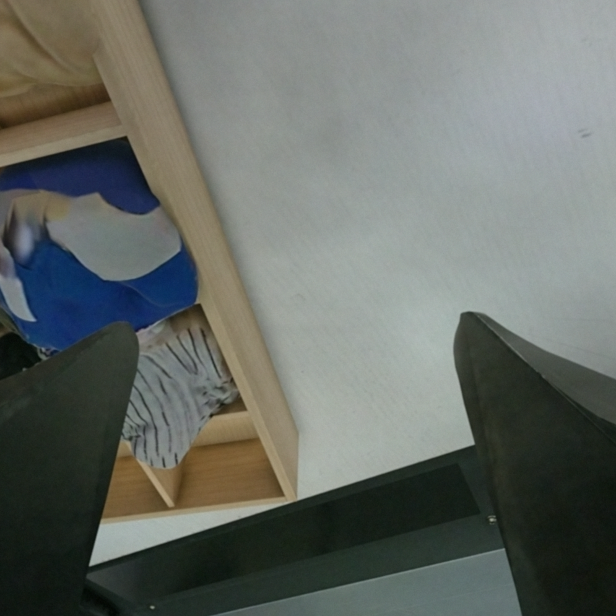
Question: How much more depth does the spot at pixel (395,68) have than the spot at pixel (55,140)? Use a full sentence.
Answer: The extra depth of the spot at pixel (395,68) over the spot at pixel (55,140) is 2.9 centimetres.

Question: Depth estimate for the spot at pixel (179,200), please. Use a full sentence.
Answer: Judging by eye, the spot at pixel (179,200) is 21.1 centimetres from the camera.

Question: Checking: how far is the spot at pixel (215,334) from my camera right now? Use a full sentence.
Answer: The camera sees the spot at pixel (215,334) at a depth of 24.1 centimetres.

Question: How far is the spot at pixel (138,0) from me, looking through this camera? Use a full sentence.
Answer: The depth at the spot at pixel (138,0) is 20.5 centimetres.

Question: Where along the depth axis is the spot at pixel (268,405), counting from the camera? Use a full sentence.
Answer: The picture puts the spot at pixel (268,405) at a depth of 29.3 centimetres.

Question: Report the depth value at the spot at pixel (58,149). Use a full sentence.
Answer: The depth of the spot at pixel (58,149) is 19.1 centimetres.

